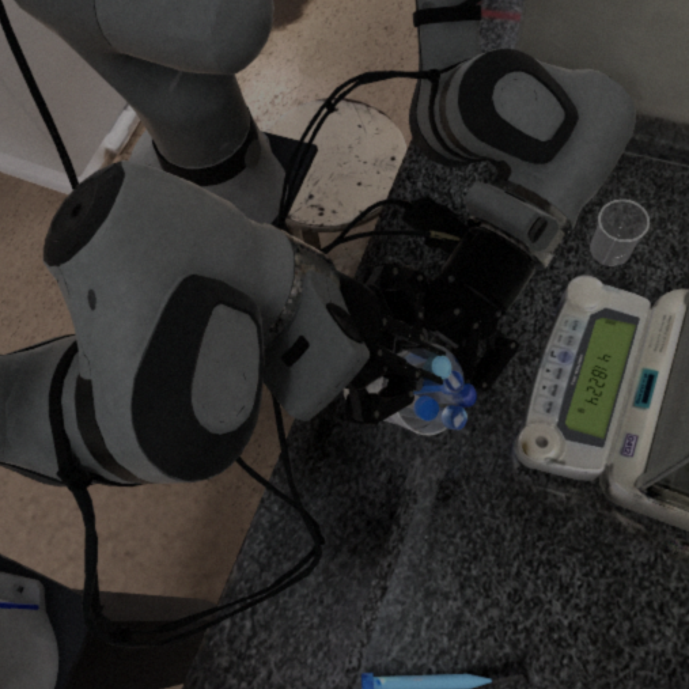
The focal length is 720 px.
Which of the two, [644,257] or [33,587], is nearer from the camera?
[33,587]

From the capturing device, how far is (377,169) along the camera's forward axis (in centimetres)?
136.1

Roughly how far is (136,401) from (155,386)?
1.2 centimetres

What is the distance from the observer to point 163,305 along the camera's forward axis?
1.229ft

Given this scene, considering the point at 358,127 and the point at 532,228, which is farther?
the point at 358,127

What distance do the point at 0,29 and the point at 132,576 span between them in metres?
1.33

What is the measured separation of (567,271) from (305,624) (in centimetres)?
48.5

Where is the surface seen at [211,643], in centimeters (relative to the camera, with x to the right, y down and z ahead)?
(-13.7, 30.4, 74.8)

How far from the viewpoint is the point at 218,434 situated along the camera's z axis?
37.8cm

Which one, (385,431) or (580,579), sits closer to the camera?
(580,579)

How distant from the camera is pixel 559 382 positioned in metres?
0.74

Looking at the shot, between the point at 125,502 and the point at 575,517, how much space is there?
1.31 meters

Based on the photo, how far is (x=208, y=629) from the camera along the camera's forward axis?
0.75 meters

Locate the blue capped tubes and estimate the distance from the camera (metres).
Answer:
(455, 684), 0.702 metres

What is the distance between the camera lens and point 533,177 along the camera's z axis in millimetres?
654

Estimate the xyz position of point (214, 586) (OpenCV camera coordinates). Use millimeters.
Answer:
(-304, 558, 1688)

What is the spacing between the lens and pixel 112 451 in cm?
37.7

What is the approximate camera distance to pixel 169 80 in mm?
678

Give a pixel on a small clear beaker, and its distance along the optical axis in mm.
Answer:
(608, 248), 802 mm
